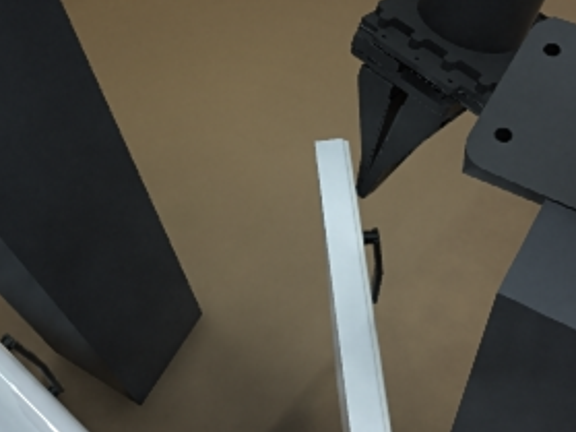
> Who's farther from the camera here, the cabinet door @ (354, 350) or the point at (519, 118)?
the cabinet door @ (354, 350)
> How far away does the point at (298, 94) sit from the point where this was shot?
124.8 cm
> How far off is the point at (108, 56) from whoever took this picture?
131.1 cm
